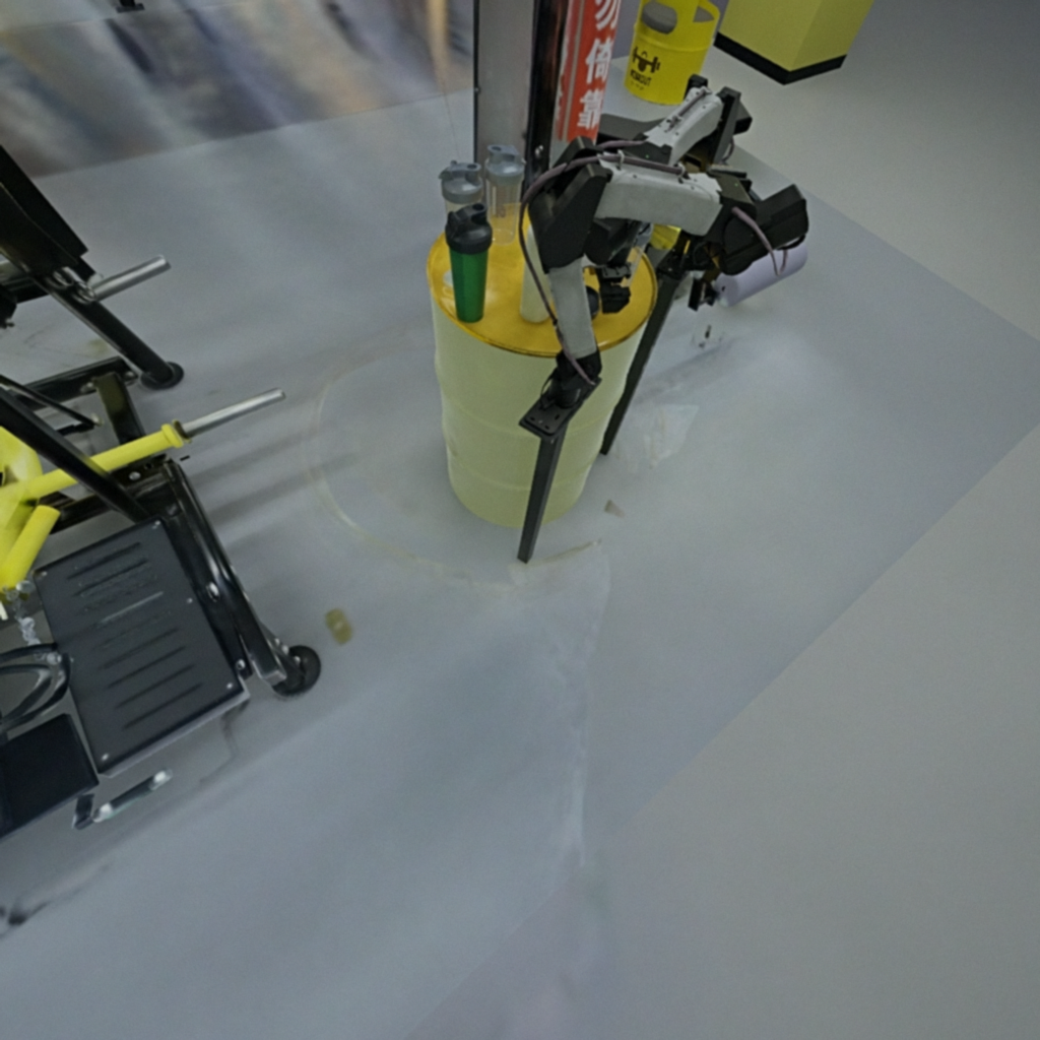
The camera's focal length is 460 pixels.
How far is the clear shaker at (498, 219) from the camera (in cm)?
111.0
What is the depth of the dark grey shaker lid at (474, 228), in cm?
89.1
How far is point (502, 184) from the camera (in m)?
1.072
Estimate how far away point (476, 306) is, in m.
1.035
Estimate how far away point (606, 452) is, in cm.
198.7
